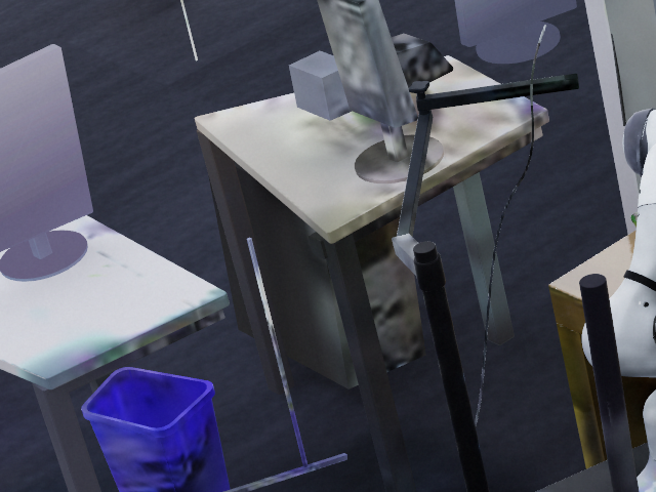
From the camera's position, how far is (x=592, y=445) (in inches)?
177.85

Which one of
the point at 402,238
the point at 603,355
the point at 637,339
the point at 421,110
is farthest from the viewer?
the point at 421,110

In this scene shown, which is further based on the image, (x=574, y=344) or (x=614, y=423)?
(x=574, y=344)

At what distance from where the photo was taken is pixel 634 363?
11.571 ft

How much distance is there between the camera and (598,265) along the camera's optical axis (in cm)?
439.3

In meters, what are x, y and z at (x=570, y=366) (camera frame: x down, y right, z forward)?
(0.222, 0.446, 4.449)

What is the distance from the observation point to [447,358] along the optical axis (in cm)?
370.7

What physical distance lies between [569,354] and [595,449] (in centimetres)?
21.0

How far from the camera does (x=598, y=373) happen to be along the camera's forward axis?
315.2cm

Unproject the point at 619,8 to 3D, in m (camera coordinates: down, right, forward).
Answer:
(-0.465, 0.571, 4.734)

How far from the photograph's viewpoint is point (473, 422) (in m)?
3.78

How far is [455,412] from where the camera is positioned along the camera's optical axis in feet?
12.33

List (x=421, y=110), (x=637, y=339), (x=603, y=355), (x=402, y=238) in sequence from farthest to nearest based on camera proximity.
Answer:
(x=421, y=110) → (x=402, y=238) → (x=637, y=339) → (x=603, y=355)

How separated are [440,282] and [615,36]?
130.3 centimetres

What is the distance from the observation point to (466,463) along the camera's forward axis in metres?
3.81

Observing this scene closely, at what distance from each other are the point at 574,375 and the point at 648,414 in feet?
2.81

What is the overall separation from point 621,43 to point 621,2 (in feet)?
0.32

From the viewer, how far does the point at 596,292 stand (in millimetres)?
3085

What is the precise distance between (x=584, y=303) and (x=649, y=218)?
0.48 meters

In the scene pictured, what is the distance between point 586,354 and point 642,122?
37.3 cm

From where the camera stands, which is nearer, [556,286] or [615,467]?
[615,467]

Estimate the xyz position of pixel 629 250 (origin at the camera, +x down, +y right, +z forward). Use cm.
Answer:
(0.8, 55.2, 441.5)

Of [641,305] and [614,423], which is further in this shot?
[641,305]
